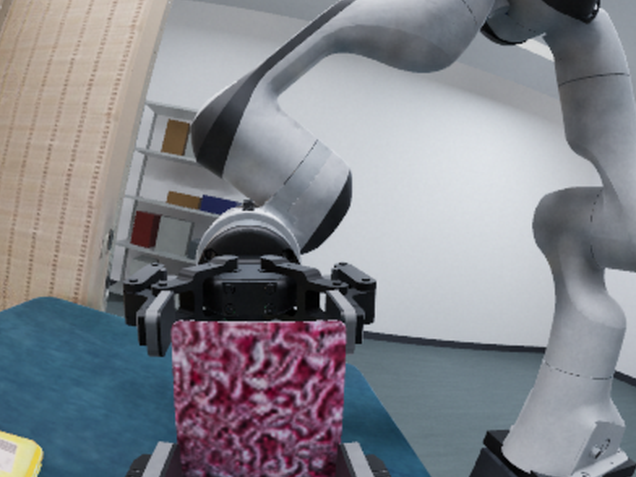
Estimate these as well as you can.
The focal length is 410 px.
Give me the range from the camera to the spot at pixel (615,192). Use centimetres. Approximately 40.2 cm.
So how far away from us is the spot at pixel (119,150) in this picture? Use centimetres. 74.9 cm.
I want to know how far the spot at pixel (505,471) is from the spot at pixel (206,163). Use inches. Close to 21.9 in.
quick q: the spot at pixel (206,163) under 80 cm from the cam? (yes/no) yes
